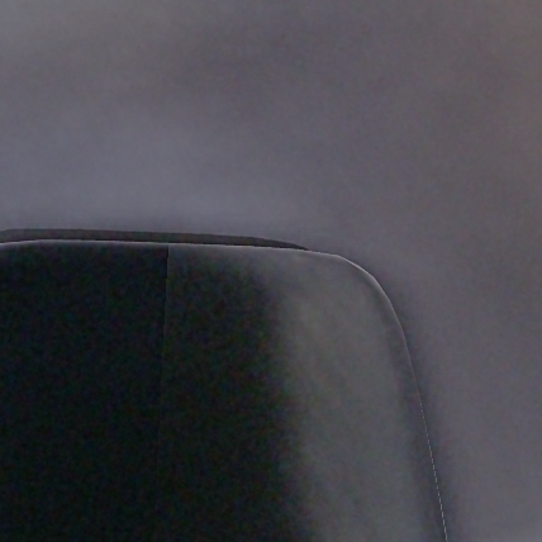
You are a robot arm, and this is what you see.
Find the real distance, not the image one, between the point at (390, 315) and the point at (495, 265). (in centimeters) Leave out the unit. 1.8
What depth would a depth sensor at the camera report for the point at (390, 315)? (in centimeters) Leave out the unit. 11.4
Which has more distance from the camera: the point at (471, 103) or the point at (388, 327)? point at (471, 103)
What distance separates the point at (495, 265) from the camera? (in centimeters) Leave out the unit. 12.8
